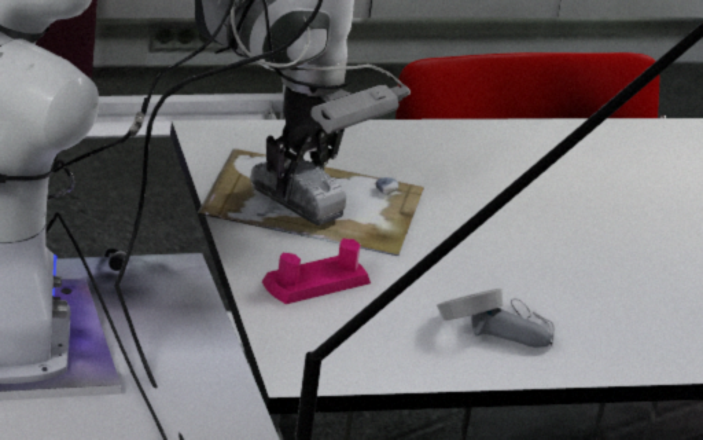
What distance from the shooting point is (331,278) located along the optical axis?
3352 millimetres

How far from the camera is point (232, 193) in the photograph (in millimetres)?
3554

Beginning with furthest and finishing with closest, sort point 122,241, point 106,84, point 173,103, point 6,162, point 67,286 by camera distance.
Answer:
point 106,84 → point 122,241 → point 173,103 → point 67,286 → point 6,162

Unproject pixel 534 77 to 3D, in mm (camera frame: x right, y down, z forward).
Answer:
(302, -234, 4071)

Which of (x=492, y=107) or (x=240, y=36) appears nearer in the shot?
(x=240, y=36)

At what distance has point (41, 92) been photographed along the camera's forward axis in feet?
9.495

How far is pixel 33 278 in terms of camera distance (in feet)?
10.004

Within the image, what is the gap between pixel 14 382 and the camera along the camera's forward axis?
3.018 meters

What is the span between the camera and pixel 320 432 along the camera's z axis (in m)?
4.356

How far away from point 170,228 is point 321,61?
5.201 ft

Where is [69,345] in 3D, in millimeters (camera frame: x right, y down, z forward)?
(-355, 158, 3106)

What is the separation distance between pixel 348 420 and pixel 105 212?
0.928 metres

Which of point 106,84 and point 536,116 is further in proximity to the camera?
point 106,84

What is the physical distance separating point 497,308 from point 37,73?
0.741 meters

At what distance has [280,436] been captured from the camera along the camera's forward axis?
4142 millimetres

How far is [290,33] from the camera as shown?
10.785 ft

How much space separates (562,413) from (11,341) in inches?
66.74

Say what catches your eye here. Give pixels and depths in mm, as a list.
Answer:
- grey whiteboard eraser [316, 208]: 3467 mm
- magenta marker holder [342, 266]: 3373 mm
